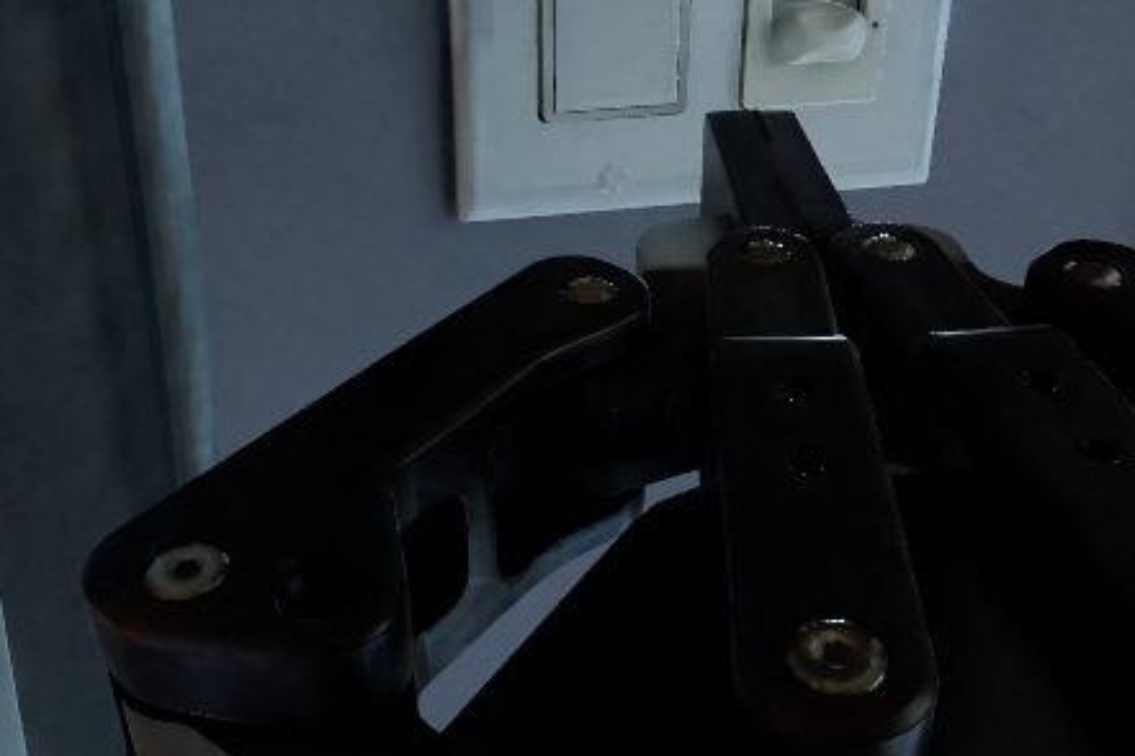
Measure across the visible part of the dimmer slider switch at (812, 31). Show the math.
True span: about 2.1 cm
Endpoints: (772, 34), (864, 28)
Span in the image = sqrt((864 - 772)^2 + (34 - 28)^2) = 92 px
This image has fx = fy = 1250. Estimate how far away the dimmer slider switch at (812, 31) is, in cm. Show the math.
Distance = focal length * true span / span in the image = 1250 * 2.1 / 92 = 28.5 cm
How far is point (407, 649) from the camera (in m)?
0.086
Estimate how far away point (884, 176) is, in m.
0.299
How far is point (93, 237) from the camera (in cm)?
21.2
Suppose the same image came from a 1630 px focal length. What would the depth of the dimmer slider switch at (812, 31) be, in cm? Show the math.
Distance = focal length * true span / span in the image = 1630 * 2.1 / 92 = 37.2 cm
